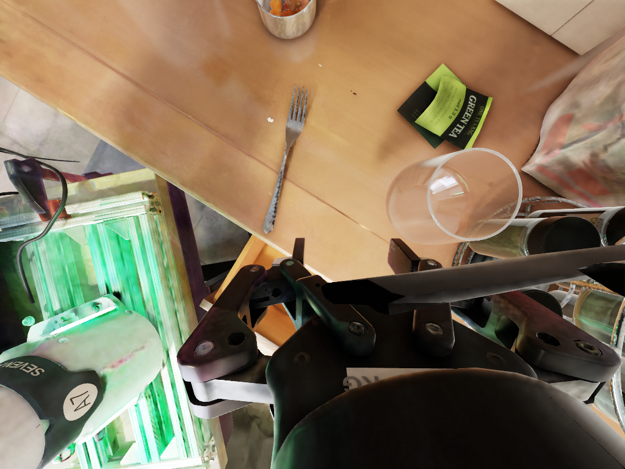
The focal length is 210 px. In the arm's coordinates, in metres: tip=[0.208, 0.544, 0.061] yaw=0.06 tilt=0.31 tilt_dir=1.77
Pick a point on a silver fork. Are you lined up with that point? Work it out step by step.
Silver fork: at (292, 131)
Spot straight below the gripper: (335, 237)
Gap right in the picture ≈ -0.058 m
Gap up in the picture ≈ 0.134 m
Picture right, in the arm's axes = (cos(yaw), sin(yaw)) = (cos(0.06), sin(0.06)) = (0.998, 0.060)
Picture up, in the arm's axes = (-sin(yaw), cos(yaw)) = (-0.060, 0.998)
Move = gap right × picture right + gap up × picture up = -0.058 × (0.998, 0.060) + 0.134 × (-0.060, 0.998) = (-0.066, 0.130) m
Target = tip + move = (0.208, 0.544) + (-0.066, 0.130) = (0.142, 0.674) m
Distance to move = √((-0.066)² + 0.130²) = 0.146 m
Lined up (within 0.02 m)? 0.146 ≥ 0.02, so no
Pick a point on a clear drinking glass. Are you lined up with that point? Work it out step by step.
Clear drinking glass: at (456, 184)
Spot straight below the gripper: (335, 237)
Gap right in the picture ≈ 0.133 m
Gap up in the picture ≈ 0.064 m
Picture right, in the arm's axes = (cos(yaw), sin(yaw)) = (cos(0.06), sin(0.06)) = (0.998, 0.060)
Picture up, in the arm's axes = (-sin(yaw), cos(yaw)) = (-0.060, 0.998)
Move = gap right × picture right + gap up × picture up = 0.133 × (0.998, 0.060) + 0.064 × (-0.060, 0.998) = (0.129, 0.072) m
Target = tip + move = (0.208, 0.544) + (0.129, 0.072) = (0.337, 0.616) m
Distance to move = √(0.129² + 0.072²) = 0.148 m
Lined up (within 0.02 m)? 0.148 ≥ 0.02, so no
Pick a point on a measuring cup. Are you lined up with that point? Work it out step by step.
Measuring cup: at (278, 24)
Spot straight below the gripper: (335, 237)
Gap right in the picture ≈ -0.071 m
Gap up in the picture ≈ 0.245 m
Picture right, in the arm's axes = (cos(yaw), sin(yaw)) = (cos(0.06), sin(0.06)) = (0.998, 0.060)
Picture up, in the arm's axes = (-sin(yaw), cos(yaw)) = (-0.060, 0.998)
Move = gap right × picture right + gap up × picture up = -0.071 × (0.998, 0.060) + 0.245 × (-0.060, 0.998) = (-0.086, 0.240) m
Target = tip + move = (0.208, 0.544) + (-0.086, 0.240) = (0.122, 0.784) m
Distance to move = √((-0.086)² + 0.240²) = 0.255 m
Lined up (within 0.02 m)? 0.255 ≥ 0.02, so no
